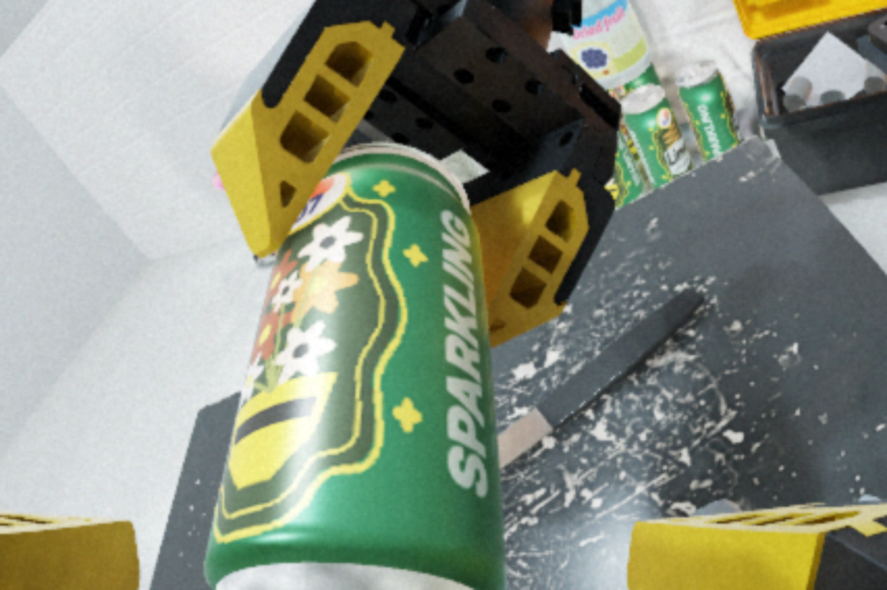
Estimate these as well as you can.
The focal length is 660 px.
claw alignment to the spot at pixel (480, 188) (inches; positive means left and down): -1.4, -3.2
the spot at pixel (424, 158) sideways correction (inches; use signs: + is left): -0.5
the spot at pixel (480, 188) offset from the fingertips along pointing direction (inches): 4.3
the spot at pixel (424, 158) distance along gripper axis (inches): 2.6
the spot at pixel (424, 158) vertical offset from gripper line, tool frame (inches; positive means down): -3.4
